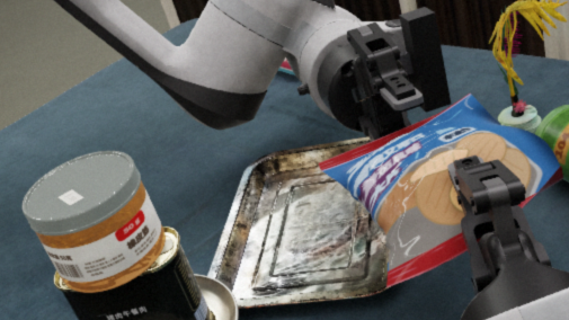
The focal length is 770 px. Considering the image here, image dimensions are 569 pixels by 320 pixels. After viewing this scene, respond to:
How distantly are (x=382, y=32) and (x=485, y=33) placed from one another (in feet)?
2.548

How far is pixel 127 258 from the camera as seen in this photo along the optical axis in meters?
0.537

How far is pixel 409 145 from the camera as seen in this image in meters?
0.532

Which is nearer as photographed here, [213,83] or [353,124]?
[353,124]

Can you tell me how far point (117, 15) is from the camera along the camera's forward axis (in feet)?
2.450

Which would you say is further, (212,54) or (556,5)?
(212,54)

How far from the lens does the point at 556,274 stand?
0.365 m

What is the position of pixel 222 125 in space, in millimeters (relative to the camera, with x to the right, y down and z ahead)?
(-63, -35, 782)

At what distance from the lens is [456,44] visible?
4.787 ft

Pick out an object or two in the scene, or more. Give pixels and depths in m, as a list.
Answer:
- yellow feather ornament (517, 117): 0.807 m

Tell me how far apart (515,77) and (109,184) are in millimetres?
425

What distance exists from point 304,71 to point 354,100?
77 millimetres

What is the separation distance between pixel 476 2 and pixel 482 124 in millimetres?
846

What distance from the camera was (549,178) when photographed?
0.467 meters

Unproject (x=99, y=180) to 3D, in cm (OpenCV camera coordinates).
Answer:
(-13.1, 1.5, 54.2)

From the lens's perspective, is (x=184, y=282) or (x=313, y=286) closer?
(x=184, y=282)

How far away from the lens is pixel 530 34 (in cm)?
119.0

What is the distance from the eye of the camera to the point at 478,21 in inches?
52.77
